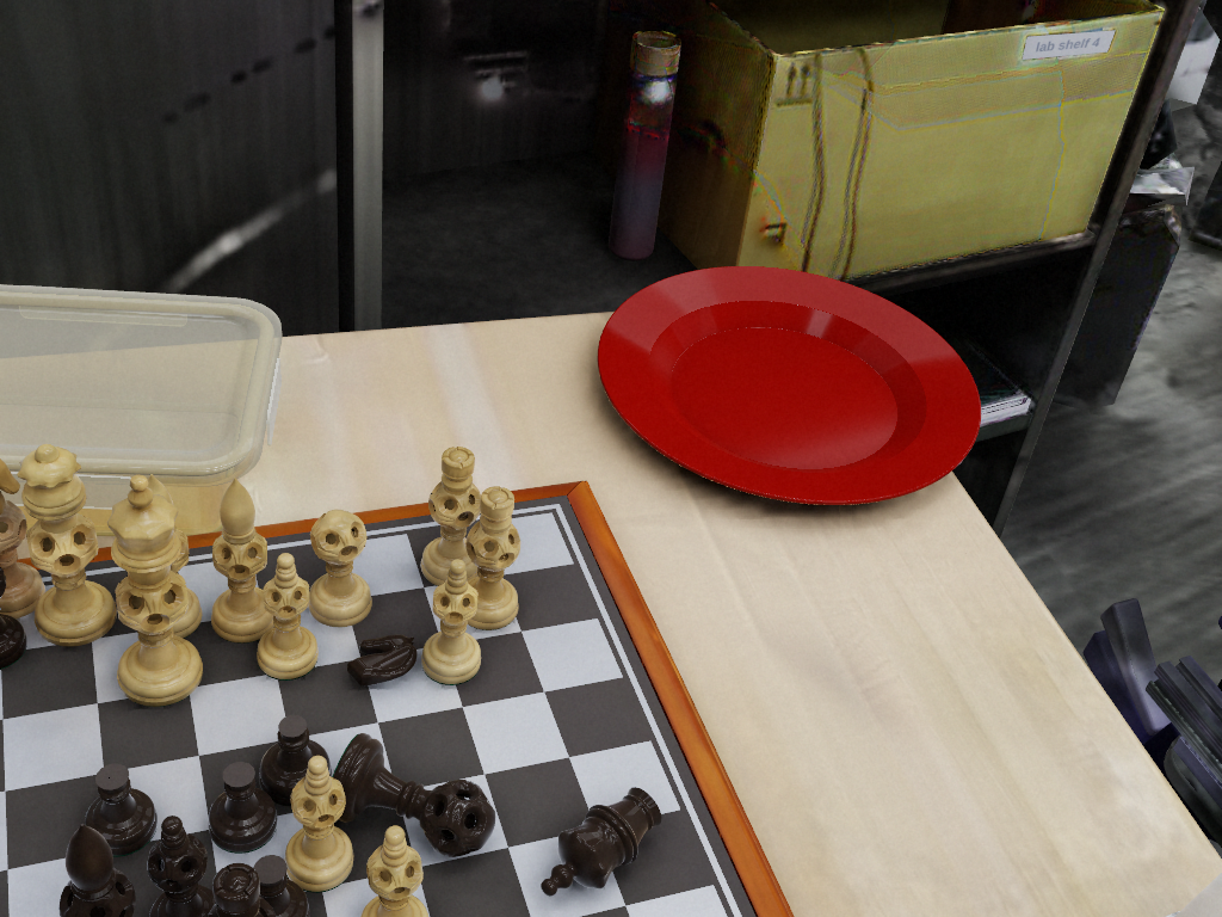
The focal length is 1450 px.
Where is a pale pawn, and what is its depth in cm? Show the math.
Pixel: (394, 898)
Opposite edges: (366, 871), (422, 871)
Apparent size = 422 − 366 = 56 px
Physical size ≈ 2.1 cm
Depth = focal length × physical size / apparent size = 1450 × 2.1 / 56 = 54.4 cm
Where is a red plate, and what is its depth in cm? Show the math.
Pixel: (739, 383)
Opposite edges: (600, 338), (978, 432)
Apparent size = √((978 − 600)² + (432 − 338)²) = 390 px
Physical size ≈ 23.9 cm
Depth = focal length × physical size / apparent size = 1450 × 23.9 / 390 = 88.9 cm
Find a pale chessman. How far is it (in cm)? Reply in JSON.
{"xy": [344, 589], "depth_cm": 69.9}
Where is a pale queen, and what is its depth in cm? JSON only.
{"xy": [91, 619], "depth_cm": 67.6}
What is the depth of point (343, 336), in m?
0.916
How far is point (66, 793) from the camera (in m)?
0.615
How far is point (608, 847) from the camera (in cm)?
59.7
